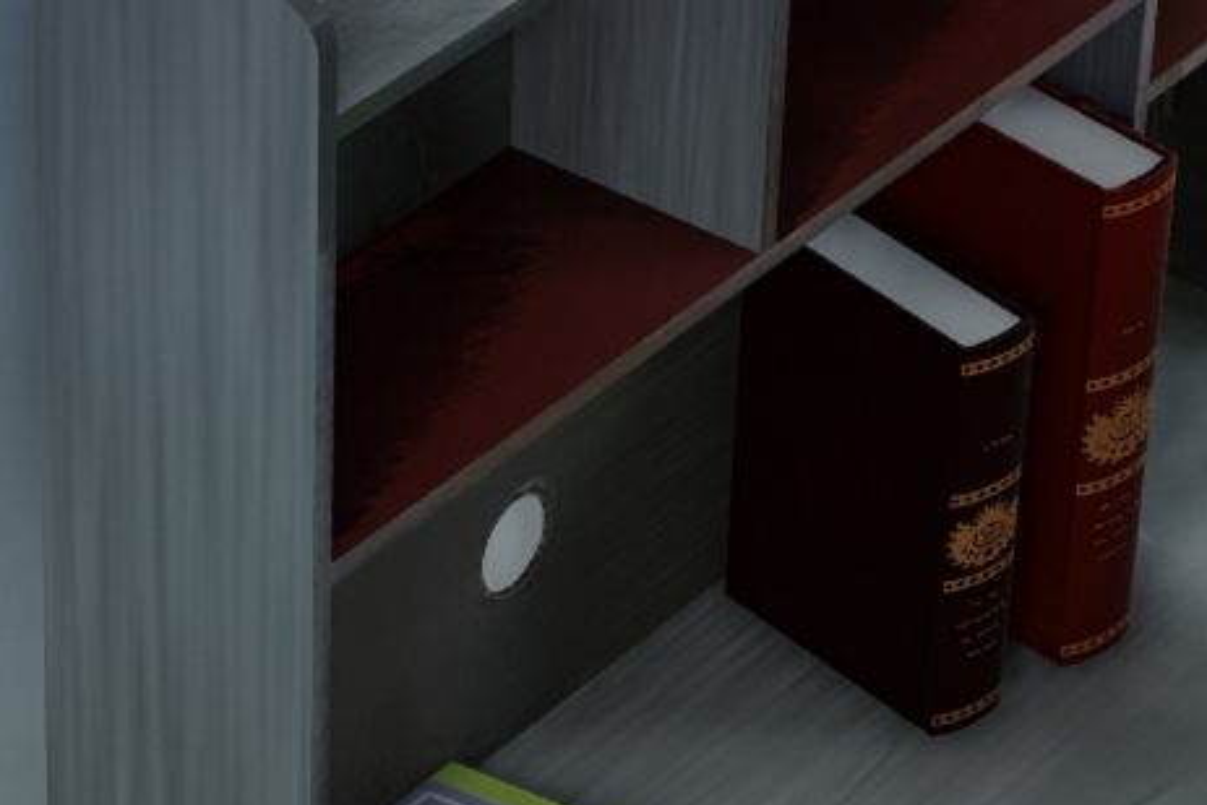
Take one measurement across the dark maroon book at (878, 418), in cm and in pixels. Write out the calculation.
Real size: about 23.1 cm
Edges: (854, 682), (896, 229)
Size in pixels = sqrt((896 - 854)^2 + (682 - 229)^2) = 455 px
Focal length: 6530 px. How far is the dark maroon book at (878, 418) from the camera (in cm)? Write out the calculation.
Depth = focal length * real size / size in pixels = 6530 * 23.1 / 455 = 331.5 cm
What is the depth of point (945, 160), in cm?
311.7
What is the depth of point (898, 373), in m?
3.067
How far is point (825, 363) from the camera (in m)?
3.106
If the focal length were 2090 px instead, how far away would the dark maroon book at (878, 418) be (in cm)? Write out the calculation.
Depth = focal length * real size / size in pixels = 2090 * 23.1 / 455 = 106.1 cm
